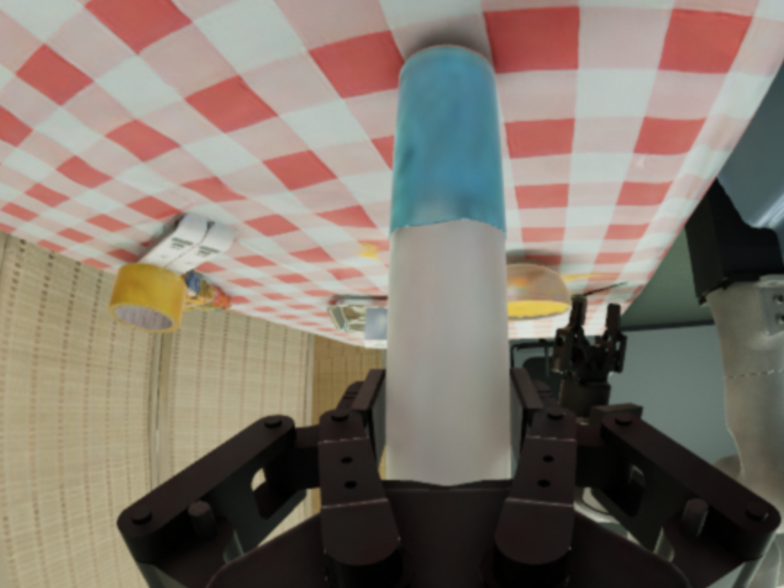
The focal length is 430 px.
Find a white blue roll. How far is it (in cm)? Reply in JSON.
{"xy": [460, 247], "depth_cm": 13.8}
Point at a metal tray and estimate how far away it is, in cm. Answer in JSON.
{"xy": [348, 321], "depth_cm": 82.8}
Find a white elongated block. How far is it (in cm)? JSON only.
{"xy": [184, 254], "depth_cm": 37.2}
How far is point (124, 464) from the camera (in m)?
0.584
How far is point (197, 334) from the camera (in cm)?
83.9
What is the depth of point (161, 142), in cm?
21.7
